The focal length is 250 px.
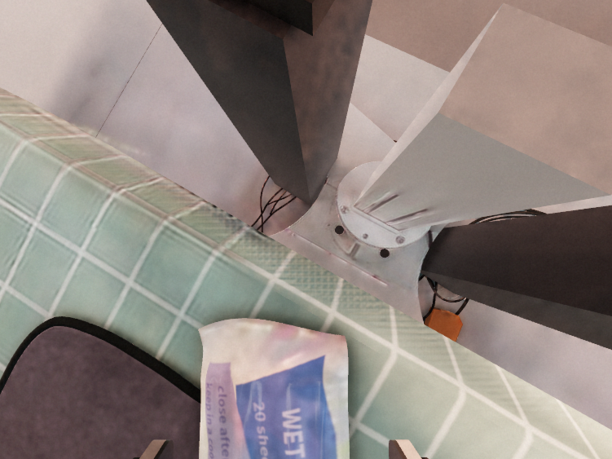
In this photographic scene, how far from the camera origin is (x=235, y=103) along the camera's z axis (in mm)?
312

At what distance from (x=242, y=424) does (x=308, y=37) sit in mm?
240

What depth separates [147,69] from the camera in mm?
876

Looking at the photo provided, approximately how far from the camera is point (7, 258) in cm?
15.3

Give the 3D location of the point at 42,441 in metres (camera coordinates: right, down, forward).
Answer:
(-0.166, 0.134, 0.139)

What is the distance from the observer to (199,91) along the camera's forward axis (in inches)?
33.98

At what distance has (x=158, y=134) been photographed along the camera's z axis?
859 millimetres

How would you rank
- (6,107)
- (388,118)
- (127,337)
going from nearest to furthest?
(127,337)
(6,107)
(388,118)

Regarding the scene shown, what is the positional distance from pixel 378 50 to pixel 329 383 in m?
0.99

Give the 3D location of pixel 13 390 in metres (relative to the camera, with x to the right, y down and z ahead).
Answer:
(-0.189, 0.104, 0.142)

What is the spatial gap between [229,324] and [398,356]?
0.311 ft

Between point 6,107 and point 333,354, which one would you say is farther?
point 6,107

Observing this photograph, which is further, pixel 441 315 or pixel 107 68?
pixel 107 68

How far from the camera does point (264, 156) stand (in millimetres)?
511

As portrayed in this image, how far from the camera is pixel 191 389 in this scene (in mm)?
138

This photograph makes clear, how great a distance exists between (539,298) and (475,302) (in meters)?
0.49

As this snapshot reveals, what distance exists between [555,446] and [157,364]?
21.8 centimetres

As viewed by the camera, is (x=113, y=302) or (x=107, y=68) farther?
(x=107, y=68)

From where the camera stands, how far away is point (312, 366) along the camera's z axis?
12.4 centimetres

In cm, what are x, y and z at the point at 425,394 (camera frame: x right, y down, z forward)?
(6.2, 8.9, 13.9)

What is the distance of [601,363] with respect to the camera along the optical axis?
30.21 inches

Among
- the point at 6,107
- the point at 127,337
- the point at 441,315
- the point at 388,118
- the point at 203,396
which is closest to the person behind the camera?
the point at 203,396

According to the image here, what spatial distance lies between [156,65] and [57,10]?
47.7 cm
